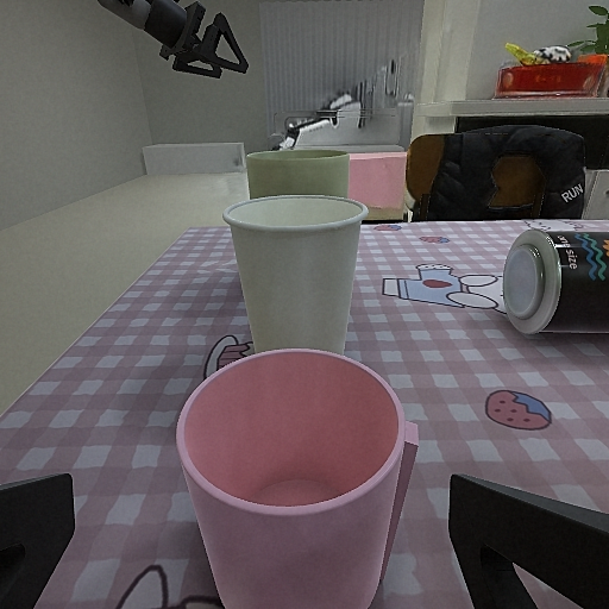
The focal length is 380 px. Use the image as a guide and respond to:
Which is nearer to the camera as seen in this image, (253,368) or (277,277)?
(253,368)

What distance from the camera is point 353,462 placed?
0.135 meters

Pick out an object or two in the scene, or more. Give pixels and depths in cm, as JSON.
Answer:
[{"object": "white paper cup", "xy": [314, 294], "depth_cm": 18.2}]

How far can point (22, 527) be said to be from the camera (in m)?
0.068

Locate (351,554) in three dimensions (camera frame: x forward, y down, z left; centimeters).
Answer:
(8.8, 5.8, -1.1)

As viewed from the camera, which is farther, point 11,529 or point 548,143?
point 548,143

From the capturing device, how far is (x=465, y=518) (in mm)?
75

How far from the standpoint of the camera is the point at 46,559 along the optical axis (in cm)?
7.5

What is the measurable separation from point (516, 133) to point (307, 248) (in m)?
1.119

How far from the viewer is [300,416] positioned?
0.138 meters

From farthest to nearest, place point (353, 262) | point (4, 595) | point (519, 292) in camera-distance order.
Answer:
point (519, 292) → point (353, 262) → point (4, 595)

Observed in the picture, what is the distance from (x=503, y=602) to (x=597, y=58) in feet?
4.960

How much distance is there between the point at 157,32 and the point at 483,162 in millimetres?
857

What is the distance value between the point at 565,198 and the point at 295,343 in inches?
43.58

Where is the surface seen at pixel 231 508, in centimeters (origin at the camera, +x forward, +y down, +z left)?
(7.7, 4.2, 1.5)

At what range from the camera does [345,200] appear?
212mm

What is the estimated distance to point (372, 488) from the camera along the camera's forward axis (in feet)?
0.263

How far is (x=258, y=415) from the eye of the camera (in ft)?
0.439
